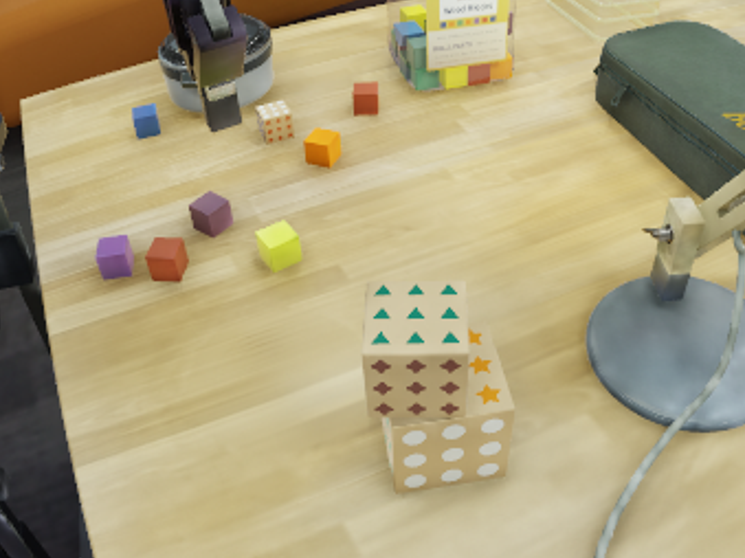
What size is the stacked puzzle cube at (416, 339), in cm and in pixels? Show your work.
Physical size ≈ 7.3 cm
Edges: (416, 281), (416, 417)
Size in pixels = 417 - 281 = 136 px
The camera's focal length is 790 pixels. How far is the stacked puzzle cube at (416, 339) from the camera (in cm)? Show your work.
Depth = focal length × physical size / size in pixels = 790 × 7.3 / 136 = 42.4 cm
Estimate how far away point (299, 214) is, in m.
0.678
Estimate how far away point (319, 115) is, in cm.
80.2
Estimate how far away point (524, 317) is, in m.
0.575
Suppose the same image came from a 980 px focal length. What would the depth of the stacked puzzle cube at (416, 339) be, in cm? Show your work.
Depth = focal length × physical size / size in pixels = 980 × 7.3 / 136 = 52.6 cm
